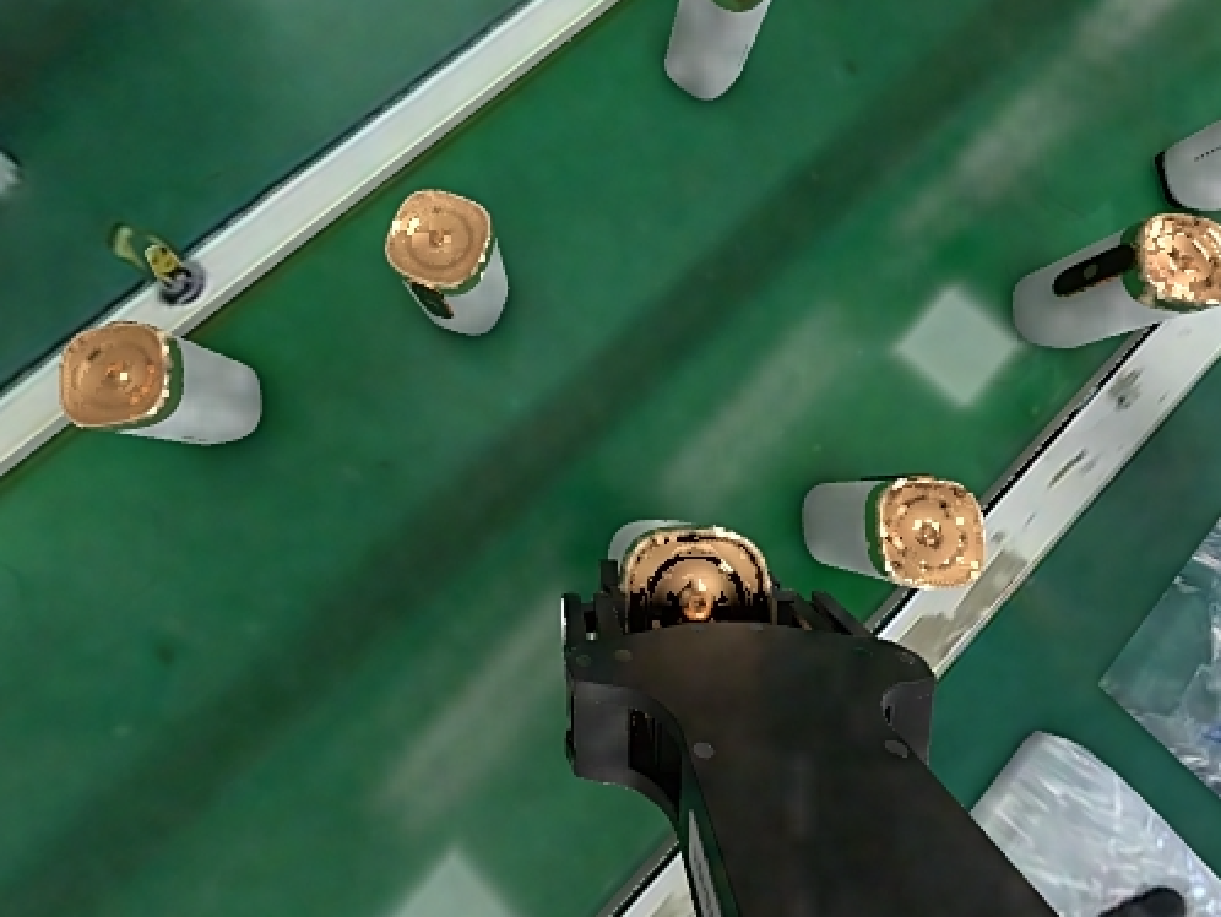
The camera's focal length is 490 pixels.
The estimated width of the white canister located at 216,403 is 5.3cm.
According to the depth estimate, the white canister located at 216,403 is 26.1cm from the camera.
